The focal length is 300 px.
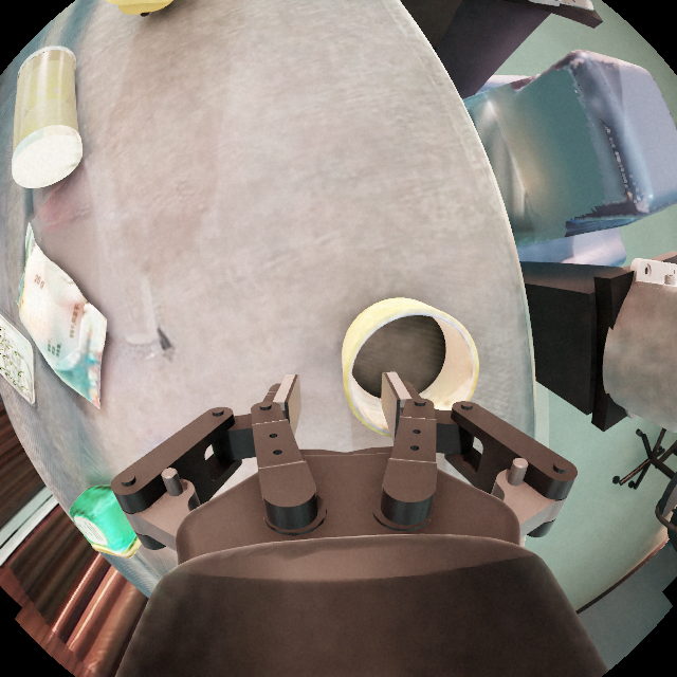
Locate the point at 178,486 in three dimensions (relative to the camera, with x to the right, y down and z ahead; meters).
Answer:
(-0.046, 0.042, 0.069)

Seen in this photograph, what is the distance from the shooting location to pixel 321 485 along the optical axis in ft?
0.230

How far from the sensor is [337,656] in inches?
0.52

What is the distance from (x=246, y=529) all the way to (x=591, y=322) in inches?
12.69

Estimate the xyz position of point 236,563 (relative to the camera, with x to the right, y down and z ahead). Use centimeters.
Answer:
(-1.1, 2.5, 2.4)

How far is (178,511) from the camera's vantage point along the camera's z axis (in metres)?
0.063

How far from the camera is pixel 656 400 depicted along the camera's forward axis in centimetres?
14.8

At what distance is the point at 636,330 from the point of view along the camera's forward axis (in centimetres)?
17.0

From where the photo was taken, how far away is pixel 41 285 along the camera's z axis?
0.581ft

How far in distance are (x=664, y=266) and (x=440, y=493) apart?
37.5 cm

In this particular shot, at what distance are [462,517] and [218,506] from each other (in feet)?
0.190

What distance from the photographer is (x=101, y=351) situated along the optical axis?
21.0 centimetres

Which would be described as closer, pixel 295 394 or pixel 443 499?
pixel 443 499

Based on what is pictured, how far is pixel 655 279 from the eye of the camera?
0.587ft

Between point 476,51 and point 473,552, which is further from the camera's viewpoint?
point 476,51

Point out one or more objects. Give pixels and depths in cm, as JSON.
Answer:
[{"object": "white snack bag", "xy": [48, 309], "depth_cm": 18.0}, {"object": "yellow tape roll", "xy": [462, 355], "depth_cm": 18.5}, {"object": "clear tube", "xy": [57, 162], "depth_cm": 14.7}]

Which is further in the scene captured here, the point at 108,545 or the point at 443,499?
the point at 108,545

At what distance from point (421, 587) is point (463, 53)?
1.782ft
